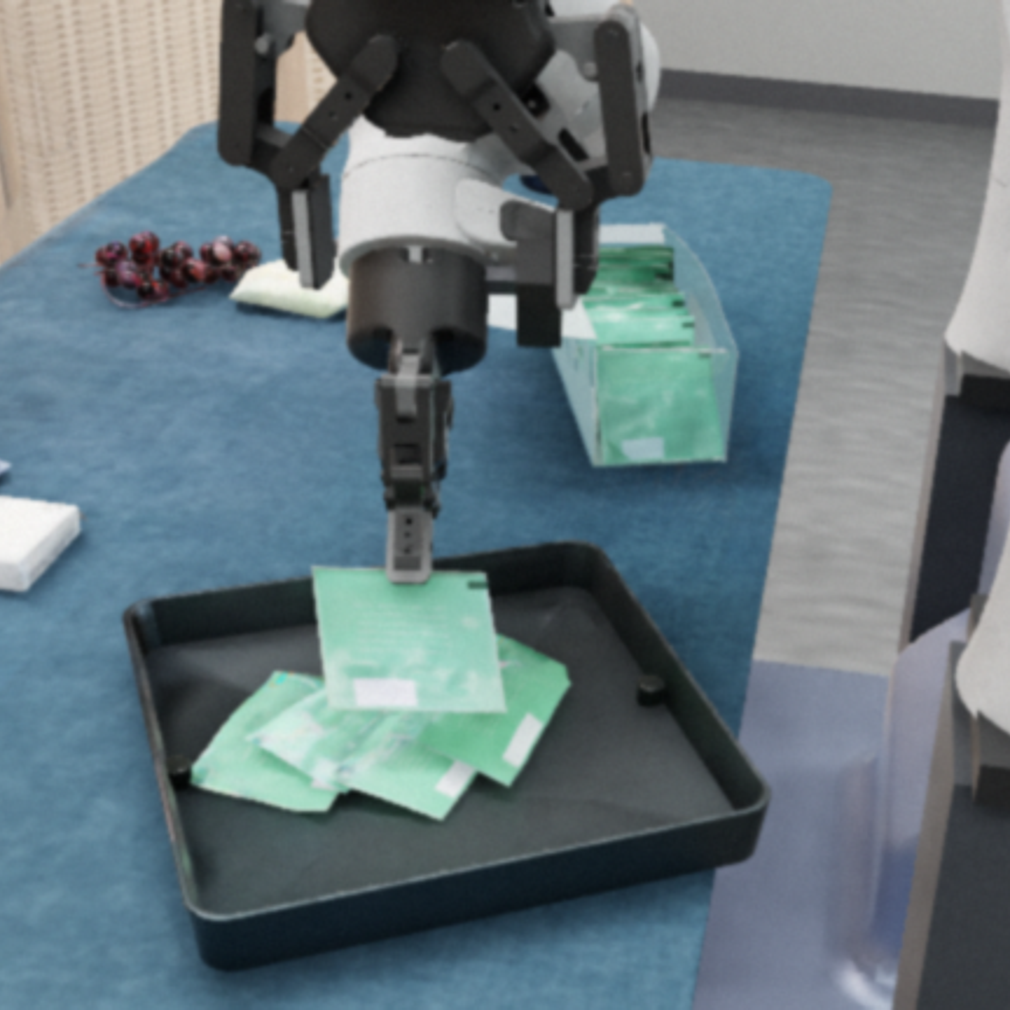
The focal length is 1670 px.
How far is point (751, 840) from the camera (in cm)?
80.6
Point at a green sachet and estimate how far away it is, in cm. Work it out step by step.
Pixel: (445, 648)
Edges: (320, 638), (495, 640)
Apparent size = √((495 - 320)² + (640 - 638)²) = 175 px
Actual size ≈ 8.8 cm
Distance = focal length × actual size / apparent size = 1670 × 8.8 / 175 = 84.0 cm
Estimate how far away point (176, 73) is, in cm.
223.9
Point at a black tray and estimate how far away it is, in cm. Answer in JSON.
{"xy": [597, 821], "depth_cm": 82.8}
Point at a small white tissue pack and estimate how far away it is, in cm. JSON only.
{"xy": [33, 538], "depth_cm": 99.7}
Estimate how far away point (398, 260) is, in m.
0.871
